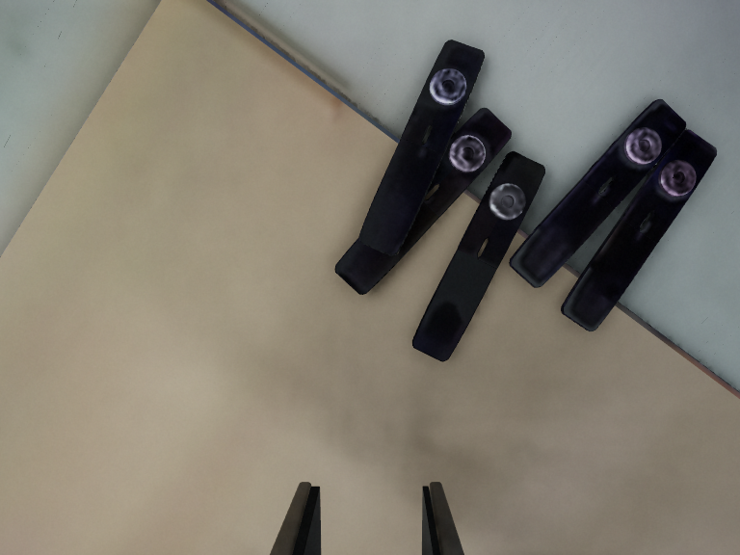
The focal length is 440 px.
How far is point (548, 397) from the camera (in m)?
0.198
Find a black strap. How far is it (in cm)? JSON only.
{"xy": [604, 265], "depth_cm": 18.9}
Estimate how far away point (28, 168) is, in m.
0.200
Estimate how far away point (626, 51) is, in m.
0.187
